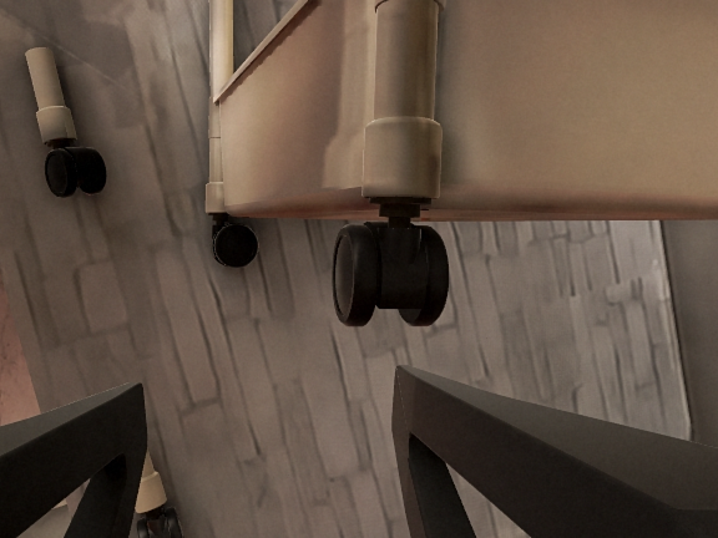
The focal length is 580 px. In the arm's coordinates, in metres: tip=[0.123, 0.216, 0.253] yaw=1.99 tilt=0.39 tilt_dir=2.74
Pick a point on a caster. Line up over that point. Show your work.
Caster: pixel (388, 265)
Spot straight below the gripper: (155, 281)
Offset right in the image: about 0.040 m
Offset up in the image: about 0.025 m
Image right, in the arm's axes = (cos(yaw), sin(yaw)) = (cos(1.99), sin(1.99)) = (-0.407, 0.913)
Image up, in the arm's axes = (-sin(yaw), cos(yaw)) = (-0.913, -0.407)
Move = offset right * image right + offset up * image up = 0.040 * (-0.407, 0.913) + 0.025 * (-0.913, -0.407) = (-0.039, 0.026) m
Goal = tip + move = (0.123, 0.216) + (-0.039, 0.026) = (0.084, 0.242) m
Length of the move = sqrt((-0.039)^2 + 0.026^2) = 0.047 m
Lined up already (within 0.02 m)? 0.047 >= 0.02, so no
